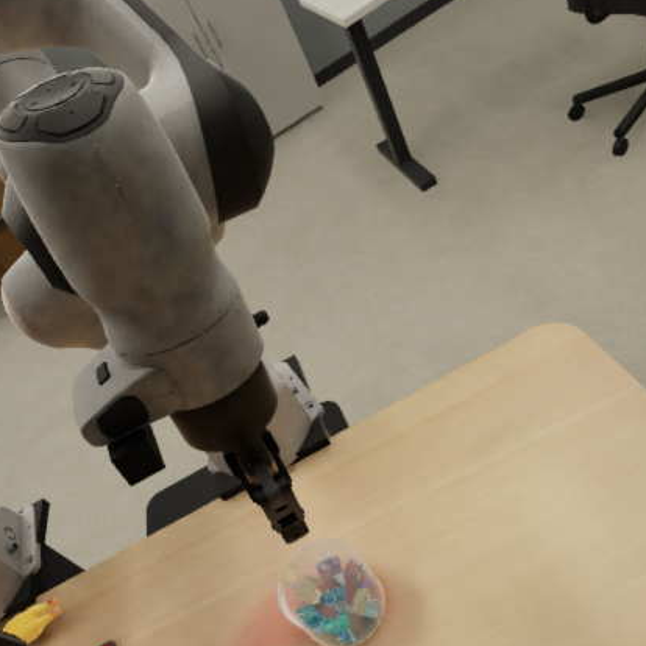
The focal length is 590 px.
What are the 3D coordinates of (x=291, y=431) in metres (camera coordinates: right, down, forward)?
(-0.043, 0.148, 0.775)

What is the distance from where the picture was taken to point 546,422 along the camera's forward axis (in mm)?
666

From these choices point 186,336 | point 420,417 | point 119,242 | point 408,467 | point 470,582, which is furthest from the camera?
point 420,417

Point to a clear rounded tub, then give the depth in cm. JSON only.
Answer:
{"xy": [372, 621], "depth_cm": 55.2}

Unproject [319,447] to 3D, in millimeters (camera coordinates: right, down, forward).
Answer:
(-5, 170, 779)

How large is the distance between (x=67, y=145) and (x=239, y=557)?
0.562m

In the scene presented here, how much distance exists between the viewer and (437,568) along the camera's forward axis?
1.917 feet

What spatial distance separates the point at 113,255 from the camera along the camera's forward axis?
0.999ft

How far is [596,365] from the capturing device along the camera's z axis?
696 millimetres

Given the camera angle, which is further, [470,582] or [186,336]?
[470,582]

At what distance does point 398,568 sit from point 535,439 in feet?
0.684

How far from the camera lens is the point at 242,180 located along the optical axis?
0.414 meters

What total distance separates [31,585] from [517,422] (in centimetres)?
72.3

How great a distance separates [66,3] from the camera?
1.490 feet

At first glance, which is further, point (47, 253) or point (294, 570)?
point (294, 570)

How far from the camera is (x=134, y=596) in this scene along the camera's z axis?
72.6 centimetres

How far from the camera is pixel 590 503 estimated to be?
0.573 m

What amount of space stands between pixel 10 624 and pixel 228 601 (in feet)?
1.103
